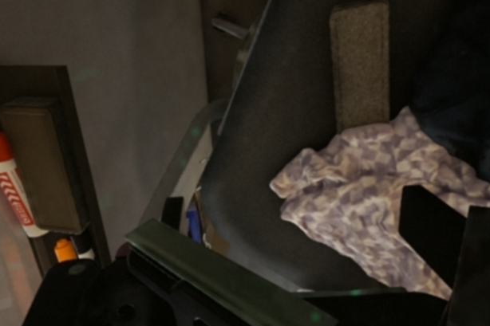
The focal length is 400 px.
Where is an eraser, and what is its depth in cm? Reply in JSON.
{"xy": [46, 147], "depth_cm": 33.9}
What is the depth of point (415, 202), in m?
0.145
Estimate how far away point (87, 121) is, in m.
0.524
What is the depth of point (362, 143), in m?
0.439
